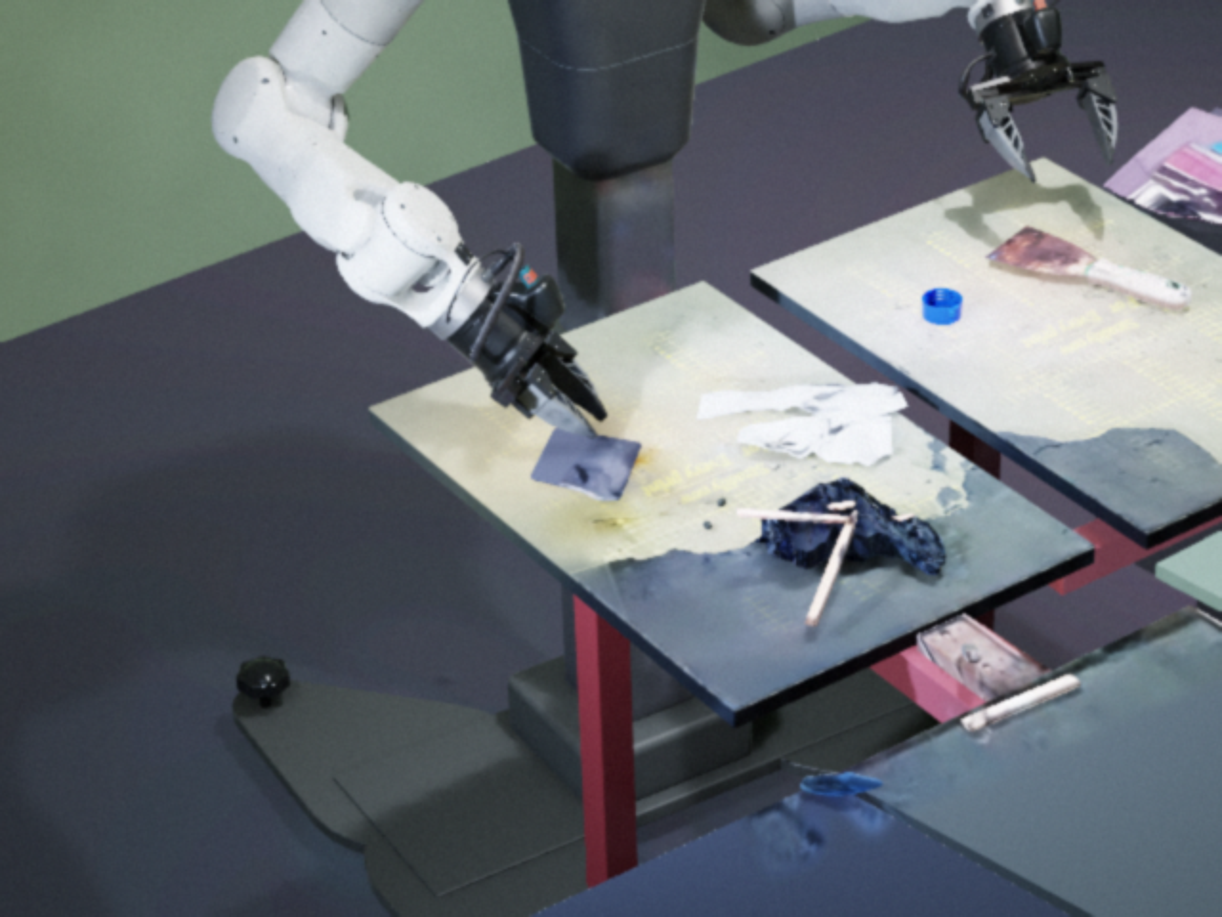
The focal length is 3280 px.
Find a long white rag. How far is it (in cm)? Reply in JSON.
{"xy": [827, 396], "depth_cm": 315.3}
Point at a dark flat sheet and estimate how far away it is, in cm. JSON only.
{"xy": [583, 465], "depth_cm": 307.0}
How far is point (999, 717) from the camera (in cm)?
272.8
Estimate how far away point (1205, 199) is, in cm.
392.0
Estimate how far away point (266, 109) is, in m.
3.229
